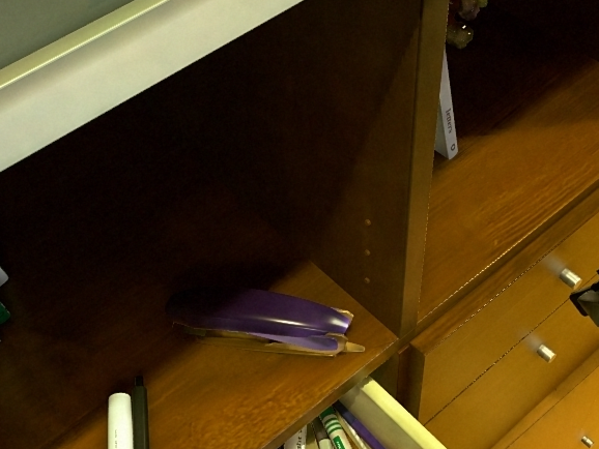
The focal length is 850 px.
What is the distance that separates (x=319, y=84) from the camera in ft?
1.652

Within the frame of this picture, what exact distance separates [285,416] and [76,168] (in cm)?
30.9

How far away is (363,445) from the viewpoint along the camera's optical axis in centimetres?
68.1

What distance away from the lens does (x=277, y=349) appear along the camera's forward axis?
0.608 metres

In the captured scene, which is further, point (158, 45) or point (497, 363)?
point (497, 363)

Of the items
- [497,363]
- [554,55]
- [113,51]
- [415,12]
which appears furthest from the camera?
[554,55]

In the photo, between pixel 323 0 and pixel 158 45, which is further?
pixel 323 0

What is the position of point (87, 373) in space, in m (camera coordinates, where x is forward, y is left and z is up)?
(0.607, 0.154, -0.109)

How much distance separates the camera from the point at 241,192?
27.44 inches

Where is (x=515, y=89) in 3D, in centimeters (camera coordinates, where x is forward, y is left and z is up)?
(77.6, -19.6, 12.3)

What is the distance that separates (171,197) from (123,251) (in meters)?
0.067

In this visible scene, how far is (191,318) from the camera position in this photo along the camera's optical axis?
23.41 inches

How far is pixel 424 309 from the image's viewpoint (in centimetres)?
62.7

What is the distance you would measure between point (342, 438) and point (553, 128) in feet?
1.060

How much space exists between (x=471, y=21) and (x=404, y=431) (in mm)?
428

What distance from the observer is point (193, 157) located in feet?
2.433

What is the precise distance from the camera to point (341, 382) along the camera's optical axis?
59.2 cm
